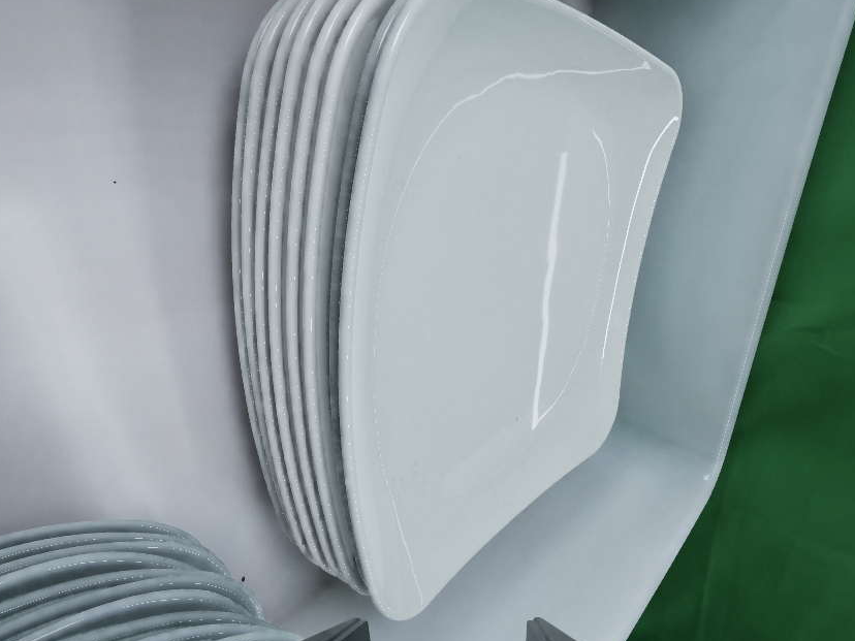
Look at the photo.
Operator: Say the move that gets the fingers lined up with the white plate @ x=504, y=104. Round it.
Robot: 1 centimeter right, 9 centimeters up
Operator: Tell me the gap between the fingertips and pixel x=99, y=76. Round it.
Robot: ~18 centimeters
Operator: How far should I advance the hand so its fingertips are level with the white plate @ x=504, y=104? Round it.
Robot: ~16 centimeters
